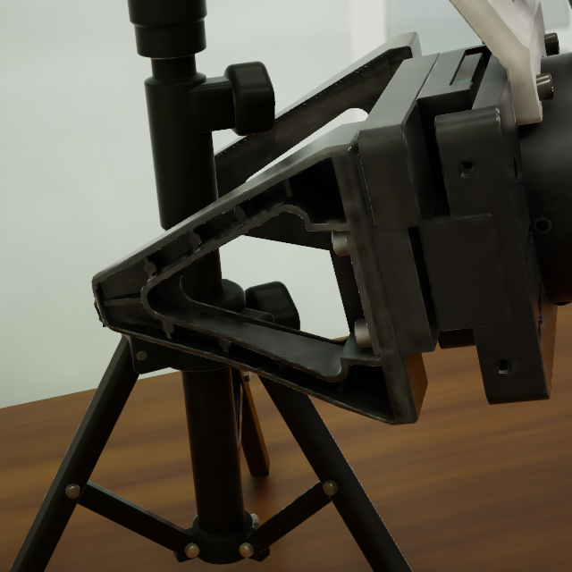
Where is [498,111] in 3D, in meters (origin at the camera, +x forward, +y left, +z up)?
(0.235, -0.040, 0.033)

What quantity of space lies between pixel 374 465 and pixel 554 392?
0.086 metres

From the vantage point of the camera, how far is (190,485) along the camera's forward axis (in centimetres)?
43.2

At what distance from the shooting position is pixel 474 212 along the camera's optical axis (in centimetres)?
24.2

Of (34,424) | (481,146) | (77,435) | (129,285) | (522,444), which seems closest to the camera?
(481,146)

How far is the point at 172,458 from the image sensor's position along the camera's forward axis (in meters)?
0.451

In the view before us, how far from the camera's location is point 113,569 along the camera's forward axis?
0.388m

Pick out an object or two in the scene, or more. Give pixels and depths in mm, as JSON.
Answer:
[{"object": "black mini tripod", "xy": [216, 450], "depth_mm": 338}]

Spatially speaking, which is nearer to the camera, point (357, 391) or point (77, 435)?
point (357, 391)

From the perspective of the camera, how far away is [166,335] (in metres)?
0.286

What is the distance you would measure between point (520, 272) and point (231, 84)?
0.314ft

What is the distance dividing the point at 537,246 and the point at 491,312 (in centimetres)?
2.5

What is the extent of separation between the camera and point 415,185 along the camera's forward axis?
24.1 centimetres

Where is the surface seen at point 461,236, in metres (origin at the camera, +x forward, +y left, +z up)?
(0.243, -0.035, 0.010)

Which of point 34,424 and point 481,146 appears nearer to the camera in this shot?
point 481,146

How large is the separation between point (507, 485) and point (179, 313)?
0.178m

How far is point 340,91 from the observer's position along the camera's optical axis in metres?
0.324

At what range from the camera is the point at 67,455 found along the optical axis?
32.7 cm
